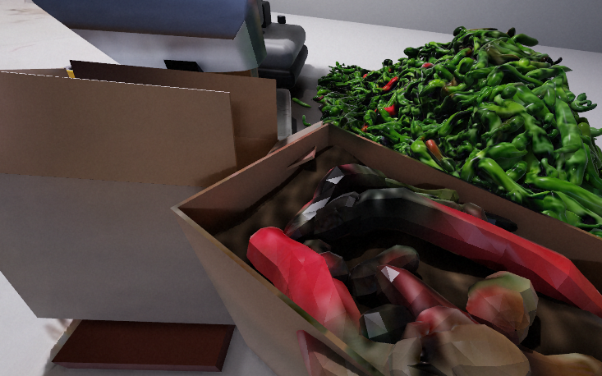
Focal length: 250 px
For this image, determine the depth of the digital scale at (89,1). Measure in centimeters. Roughly is fine. Answer in a sentence. The distance from the camera to the digital scale at (89,1) is 34 centimetres.
Is the surface at (185,59) nearer to the camera than the surface at (57,134), or the other way round? Answer in a sentence. For the surface at (57,134) versus the surface at (185,59), closer to the camera is the surface at (57,134).
How far does the camera sit from the surface at (406,320)? Measure in centimeters. Roughly is fine. Answer in a sentence. In camera coordinates, the surface at (406,320) has a depth of 12 centimetres.
Quick one: depth of the surface at (310,136)? Measure in centimeters. Roughly is fine. Answer in a sentence. Along the camera's viewing axis, the surface at (310,136) is 26 centimetres out.
what depth is the surface at (495,307) at
Measure in centimeters. Roughly is fine. Answer in a sentence. The image puts the surface at (495,307) at a depth of 11 centimetres.
